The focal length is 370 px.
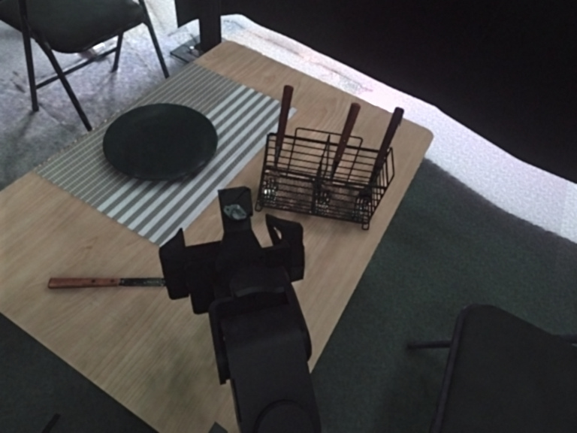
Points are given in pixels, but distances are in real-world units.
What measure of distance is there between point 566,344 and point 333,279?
563mm

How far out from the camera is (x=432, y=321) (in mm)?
1262

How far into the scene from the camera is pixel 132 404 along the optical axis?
481mm

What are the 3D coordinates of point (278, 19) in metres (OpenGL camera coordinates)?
(-0.050, 0.970, -1.843)

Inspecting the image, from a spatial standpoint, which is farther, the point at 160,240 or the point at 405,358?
the point at 405,358

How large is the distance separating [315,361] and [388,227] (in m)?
1.009

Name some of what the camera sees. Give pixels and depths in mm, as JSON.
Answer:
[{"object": "wooden handled utensil", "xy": [345, 134], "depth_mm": 593}, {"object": "black wire utensil holder", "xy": [318, 177], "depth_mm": 579}, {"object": "knife", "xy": [95, 281], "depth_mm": 559}, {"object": "round plate", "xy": [175, 137], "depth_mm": 756}]

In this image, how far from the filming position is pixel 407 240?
1.446 meters

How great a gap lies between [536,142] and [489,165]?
30.1 cm

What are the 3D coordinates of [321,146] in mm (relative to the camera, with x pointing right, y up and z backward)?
(72, 149, -805)

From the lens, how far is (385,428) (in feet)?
3.459

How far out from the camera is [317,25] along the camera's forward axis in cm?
172.1

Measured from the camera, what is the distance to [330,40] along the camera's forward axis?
174.8cm

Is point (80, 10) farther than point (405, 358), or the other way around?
point (80, 10)

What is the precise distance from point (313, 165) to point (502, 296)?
100.6cm

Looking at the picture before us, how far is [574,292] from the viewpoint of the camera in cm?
140.2

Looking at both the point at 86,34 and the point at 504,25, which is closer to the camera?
the point at 86,34

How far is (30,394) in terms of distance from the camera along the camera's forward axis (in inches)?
39.14
